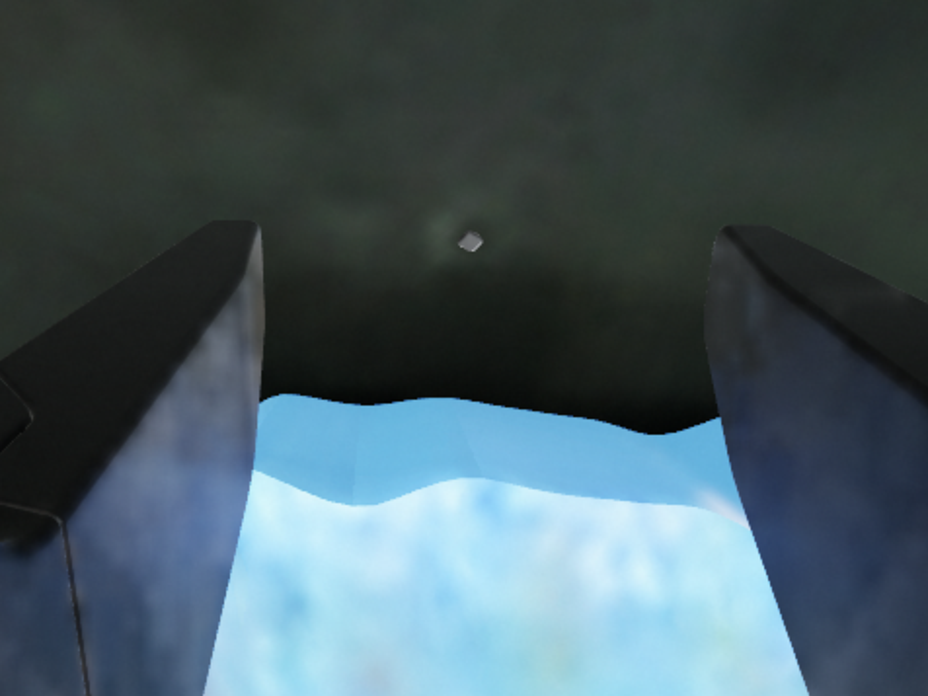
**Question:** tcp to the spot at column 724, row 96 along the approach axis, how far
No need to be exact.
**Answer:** The approach depth from the fingertips to the spot at column 724, row 96 is about 0.02 m.

